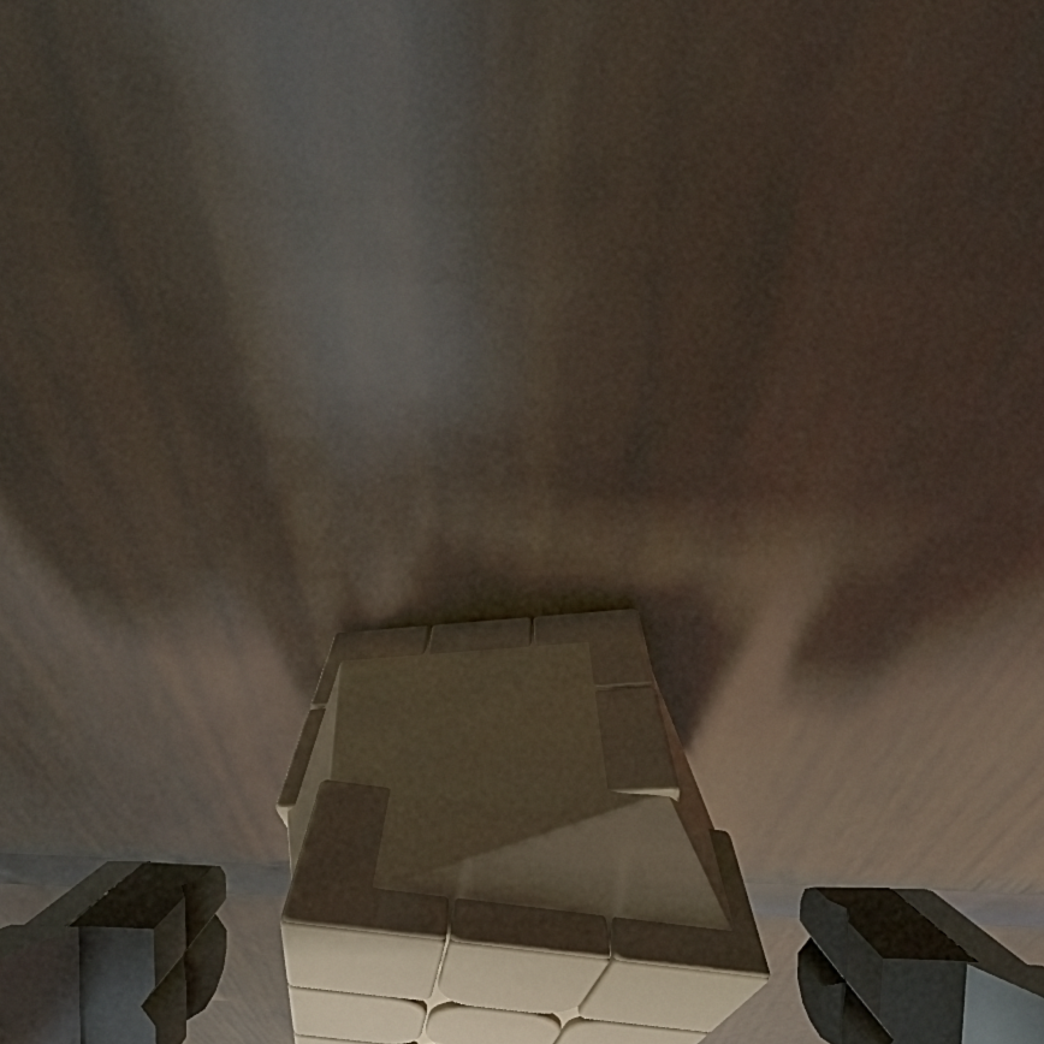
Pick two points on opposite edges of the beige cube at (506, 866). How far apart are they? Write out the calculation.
True size ≈ 5.5 cm
Opposite edges: (290, 884), (733, 848)
Size in pixels = √((733 - 290)² + (884 - 848)²) = 444 px
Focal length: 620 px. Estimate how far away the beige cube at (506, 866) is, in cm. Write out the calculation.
Depth = focal length · true size / size in pixels = 620 · 5.5 / 444 = 7.7 cm
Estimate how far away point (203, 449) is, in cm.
9.2
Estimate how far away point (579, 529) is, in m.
0.097
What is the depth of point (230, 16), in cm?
6.2
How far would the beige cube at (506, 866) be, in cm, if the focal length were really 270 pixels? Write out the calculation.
Depth = focal length · true size / size in pixels = 270 · 5.5 / 444 = 3.3 cm
